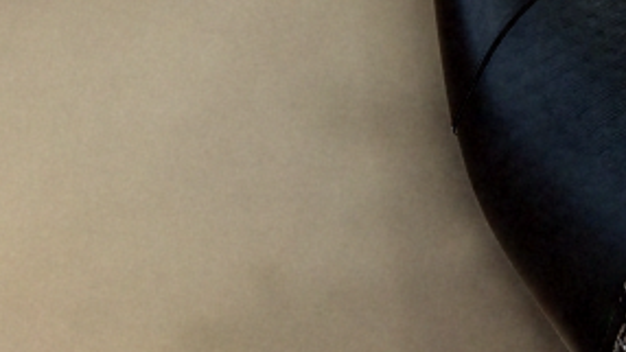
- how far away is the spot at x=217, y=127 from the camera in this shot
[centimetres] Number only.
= 30.6
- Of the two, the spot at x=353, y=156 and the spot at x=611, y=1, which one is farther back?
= spot at x=353, y=156
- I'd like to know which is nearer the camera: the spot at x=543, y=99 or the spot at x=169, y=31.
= spot at x=543, y=99
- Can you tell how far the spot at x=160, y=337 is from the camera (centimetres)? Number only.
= 30.6
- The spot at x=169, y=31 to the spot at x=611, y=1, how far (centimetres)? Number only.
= 13.5
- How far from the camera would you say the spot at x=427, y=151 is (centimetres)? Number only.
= 30.1
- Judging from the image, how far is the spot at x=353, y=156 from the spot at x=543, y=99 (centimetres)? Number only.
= 7.0
